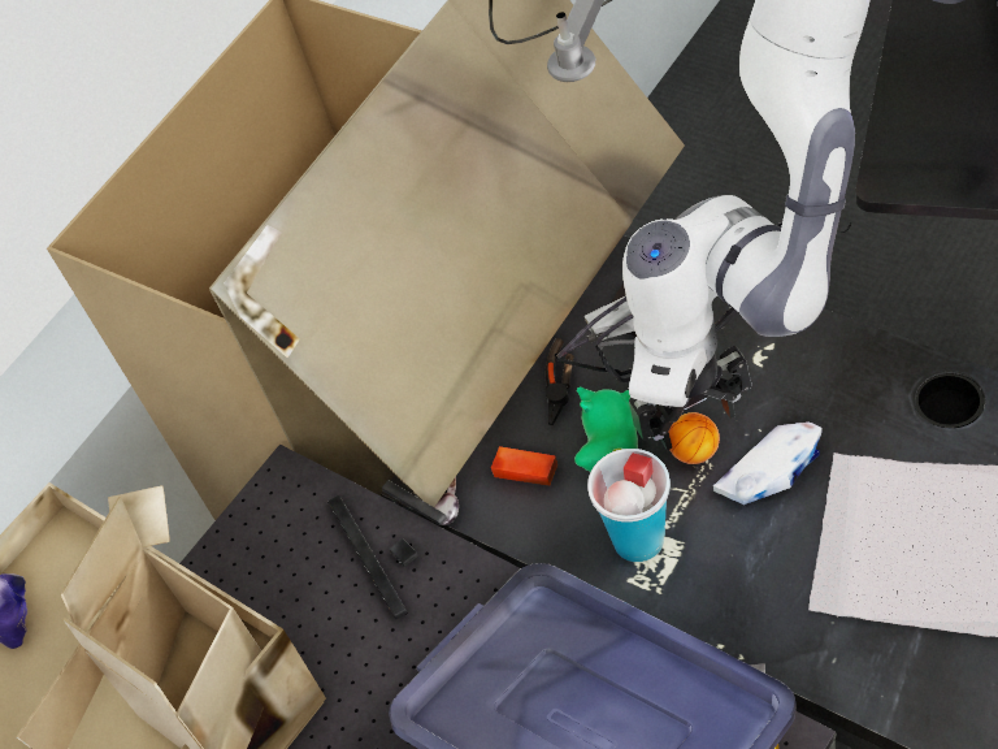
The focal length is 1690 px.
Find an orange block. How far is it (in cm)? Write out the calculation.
Position in the image: (503, 467)
Edge pixels: (493, 461), (554, 471)
Apparent size = √((554 - 493)² + (471 - 461)²) = 62 px
Physical size ≈ 7.7 cm
Depth = focal length · physical size / apparent size = 1690 · 7.7 / 62 = 209.9 cm
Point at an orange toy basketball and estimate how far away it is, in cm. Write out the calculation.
Position in the image: (698, 433)
Edge pixels: (675, 456), (712, 420)
Apparent size = √((712 - 675)² + (456 - 420)²) = 52 px
Physical size ≈ 6.2 cm
Depth = focal length · physical size / apparent size = 1690 · 6.2 / 52 = 201.5 cm
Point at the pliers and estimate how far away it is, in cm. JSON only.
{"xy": [560, 395], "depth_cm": 214.9}
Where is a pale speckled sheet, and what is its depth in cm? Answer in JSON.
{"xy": [919, 549], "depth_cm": 192.4}
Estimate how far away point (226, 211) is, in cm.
235.6
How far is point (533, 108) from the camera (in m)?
2.178
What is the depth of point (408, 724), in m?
1.731
